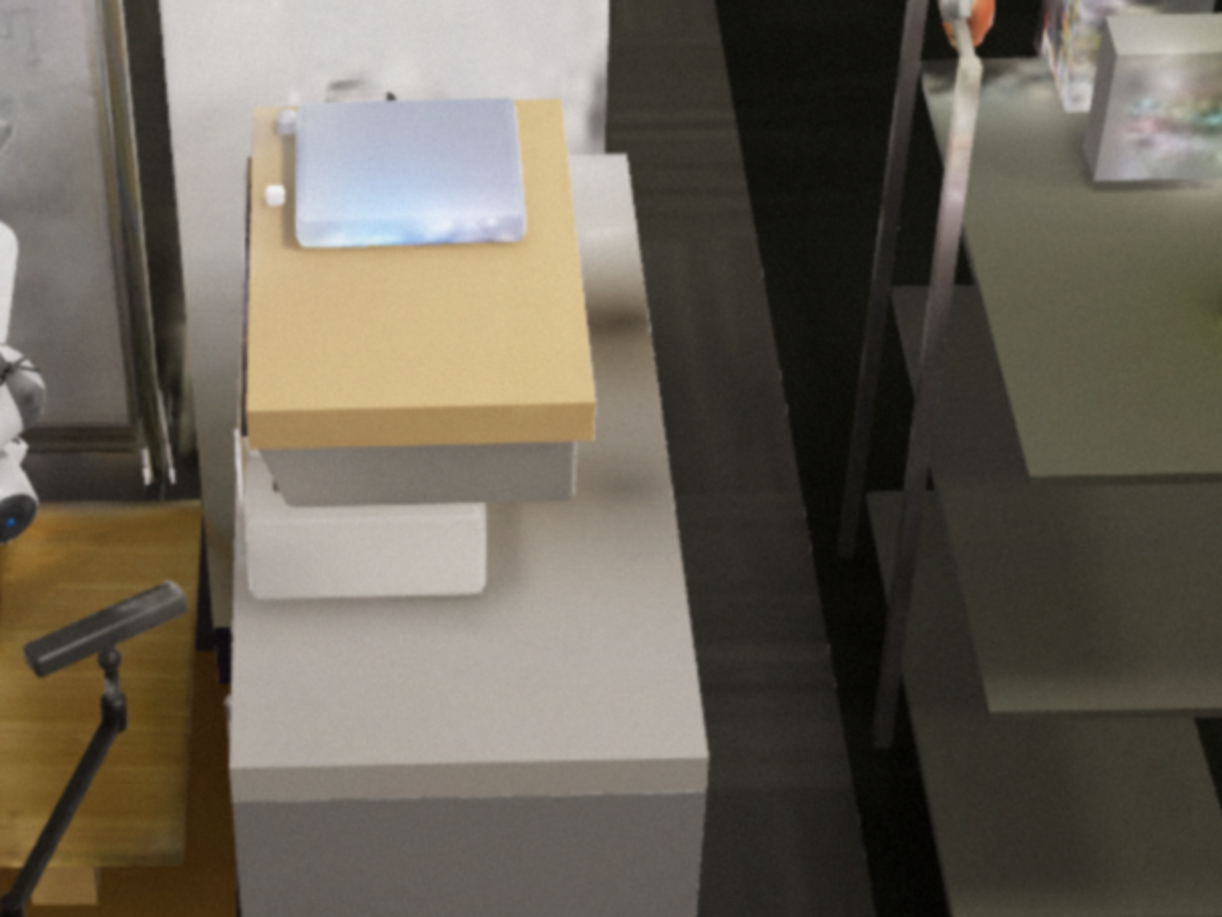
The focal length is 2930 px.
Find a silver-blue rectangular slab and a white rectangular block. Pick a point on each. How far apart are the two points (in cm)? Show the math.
Silver-blue rectangular slab: at (404, 181), depth: about 296.3 cm
White rectangular block: at (364, 564), depth: about 292.4 cm
Difference in the image plane: about 38.3 cm
Depth difference = 296.3 - 292.4 = 3.9 cm
Distance = sqrt(difference in the image plane^2 + depth difference^2) = sqrt(38.3^2 + 3.9^2) = 38.5 cm
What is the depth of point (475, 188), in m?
2.951
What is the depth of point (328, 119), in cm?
304.8
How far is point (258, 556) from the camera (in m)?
2.917
